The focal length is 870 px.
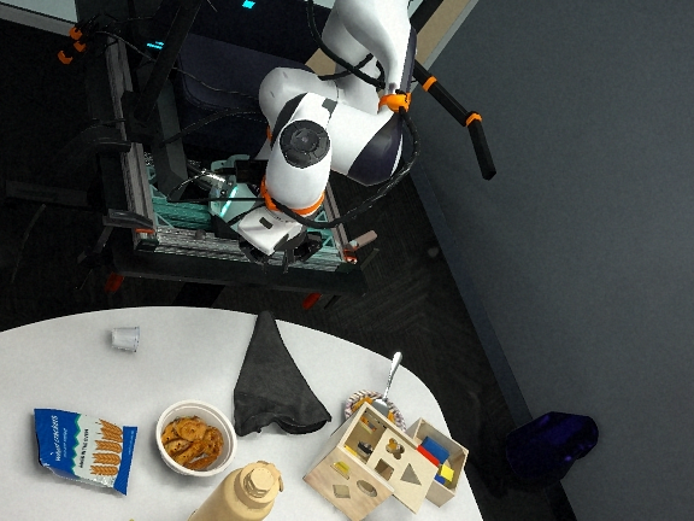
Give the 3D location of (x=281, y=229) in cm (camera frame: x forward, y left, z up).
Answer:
(126.7, 9.5, 4.5)

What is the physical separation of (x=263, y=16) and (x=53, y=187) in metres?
1.096

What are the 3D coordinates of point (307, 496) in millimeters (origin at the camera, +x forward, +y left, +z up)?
(1695, 76, -457)

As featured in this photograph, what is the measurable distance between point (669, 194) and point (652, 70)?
43.1 centimetres

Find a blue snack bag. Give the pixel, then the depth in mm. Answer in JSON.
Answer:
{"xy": [89, 446], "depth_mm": 1503}

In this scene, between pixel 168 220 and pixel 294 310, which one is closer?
pixel 168 220

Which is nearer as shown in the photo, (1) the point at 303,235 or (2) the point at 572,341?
(1) the point at 303,235

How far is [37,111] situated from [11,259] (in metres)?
0.668

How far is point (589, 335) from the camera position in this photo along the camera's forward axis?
9.855ft

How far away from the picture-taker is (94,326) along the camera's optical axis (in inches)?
66.61

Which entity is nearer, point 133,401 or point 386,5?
point 386,5

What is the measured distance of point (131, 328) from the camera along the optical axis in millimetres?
1679

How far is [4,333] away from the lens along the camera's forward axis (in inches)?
62.43

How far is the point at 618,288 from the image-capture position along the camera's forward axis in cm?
291.8

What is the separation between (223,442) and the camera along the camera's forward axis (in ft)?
5.317

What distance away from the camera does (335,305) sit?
10.384ft

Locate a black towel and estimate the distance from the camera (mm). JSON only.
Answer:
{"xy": [266, 367], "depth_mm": 1827}

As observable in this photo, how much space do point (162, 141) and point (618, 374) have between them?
5.860ft

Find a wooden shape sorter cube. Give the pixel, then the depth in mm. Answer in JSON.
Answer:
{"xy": [368, 476], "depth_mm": 1628}

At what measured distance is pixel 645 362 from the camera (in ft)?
9.199
